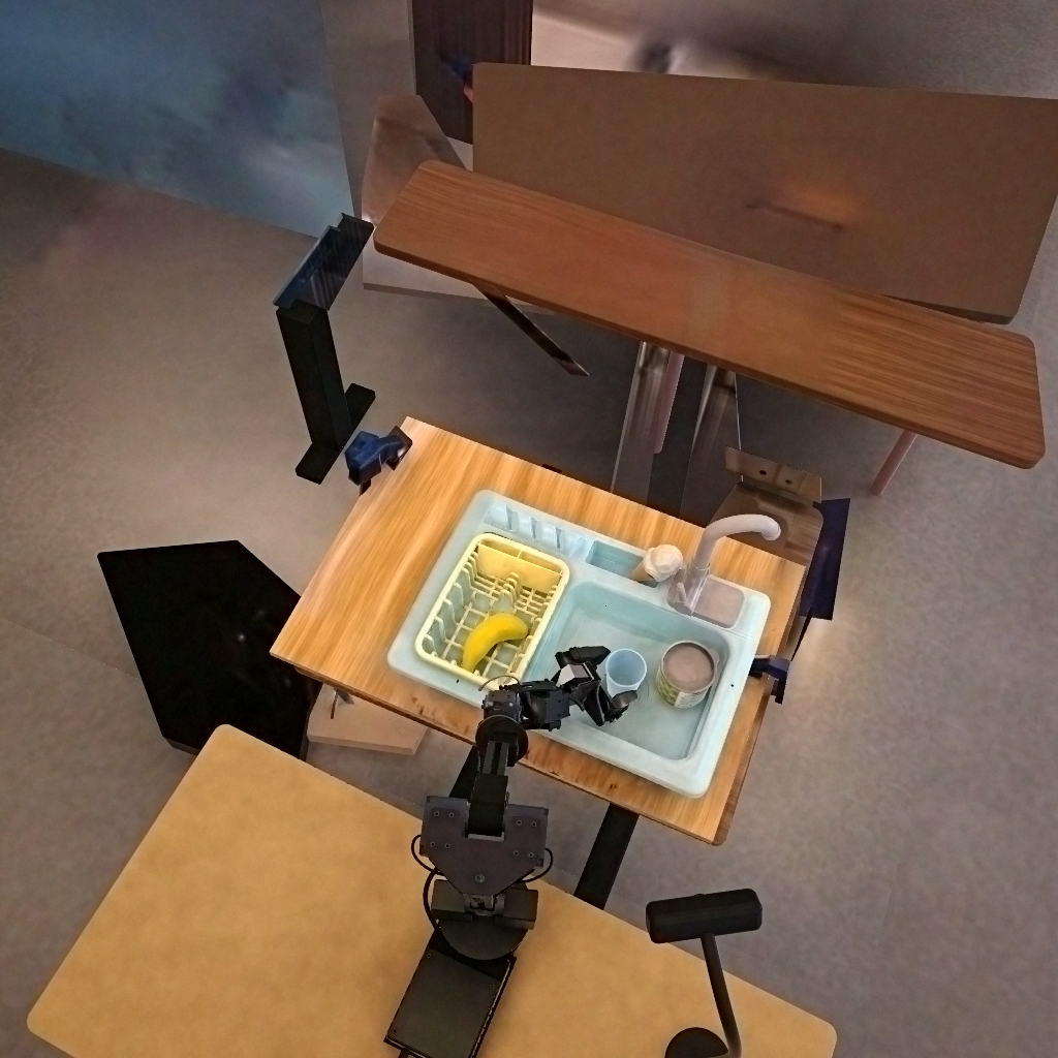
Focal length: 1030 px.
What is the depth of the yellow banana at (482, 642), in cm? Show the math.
Physical size ≈ 8.2 cm
Opposite edges: (462, 656), (519, 619)
Size in pixels = √((519 - 462)² + (656 - 619)²) = 68 px
Distance = focal length · physical size / size in pixels = 1030 · 8.2 / 68 = 124.2 cm
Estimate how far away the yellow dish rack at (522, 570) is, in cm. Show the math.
Physical size ≈ 13.2 cm
Opposite edges: (444, 587), (542, 634)
Size in pixels = √((542 - 444)² + (634 - 587)²) = 109 px
Distance = focal length · physical size / size in pixels = 1030 · 13.2 / 109 = 124.7 cm
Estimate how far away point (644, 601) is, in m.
1.256
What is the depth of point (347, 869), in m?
1.198
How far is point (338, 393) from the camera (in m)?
2.137
